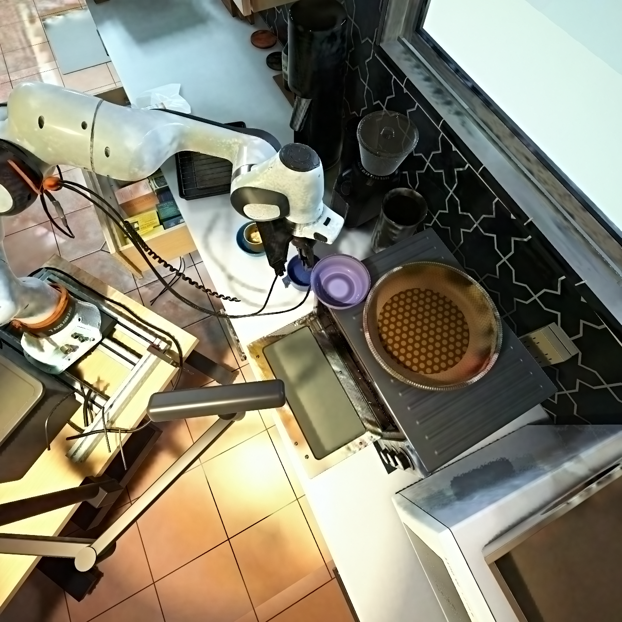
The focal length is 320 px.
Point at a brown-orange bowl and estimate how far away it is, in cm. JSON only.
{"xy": [425, 314], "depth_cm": 64.7}
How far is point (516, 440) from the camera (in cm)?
72.8
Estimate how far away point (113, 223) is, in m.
1.114
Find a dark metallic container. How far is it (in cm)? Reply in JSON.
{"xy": [398, 213], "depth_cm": 94.3}
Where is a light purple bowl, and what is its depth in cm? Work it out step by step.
Pixel: (340, 282)
Edge pixels: (314, 293), (366, 268)
Span in pixels = √((366 - 314)² + (293 - 268)²) = 58 px
Physical span ≈ 11.8 cm
Distance from the camera = focal length × physical span / span in pixels = 320 × 11.8 / 58 = 65.1 cm
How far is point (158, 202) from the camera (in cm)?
127.6
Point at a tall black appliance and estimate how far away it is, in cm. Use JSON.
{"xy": [319, 48], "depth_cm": 74.0}
